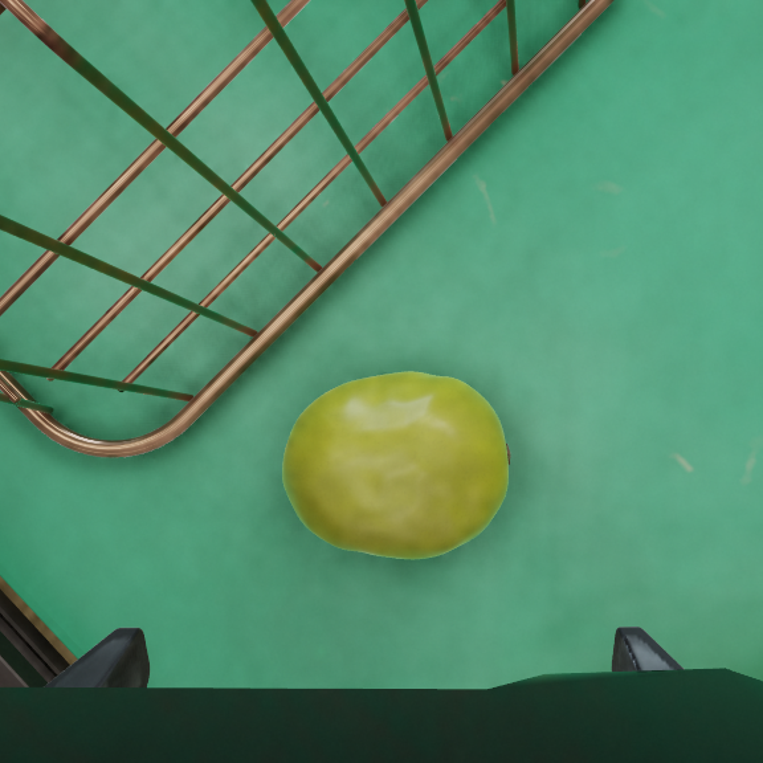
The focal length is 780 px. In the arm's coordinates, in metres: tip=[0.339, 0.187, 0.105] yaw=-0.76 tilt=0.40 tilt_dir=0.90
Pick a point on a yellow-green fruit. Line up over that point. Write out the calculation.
Yellow-green fruit: pixel (448, 485)
Spot straight below the gripper: (412, 544)
Offset right in the image ≈ 0.010 m
Offset up in the image ≈ 0.022 m
Image right, in the arm's axes = (cos(yaw), sin(yaw)) = (cos(-0.76), sin(-0.76)) = (0.725, -0.689)
Image up, in the arm's axes = (-sin(yaw), cos(yaw)) = (0.689, 0.725)
Move = offset right * image right + offset up * image up = 0.010 * (0.725, -0.689) + 0.022 * (0.689, 0.725) = (0.022, 0.009) m
New position = tip + move = (0.339, 0.187) + (0.022, 0.009) = (0.361, 0.196) m
Length of the move = sqrt(0.022^2 + 0.009^2) = 0.024 m
Already lined up (within 0.02 m)? 0.024 >= 0.02, so no
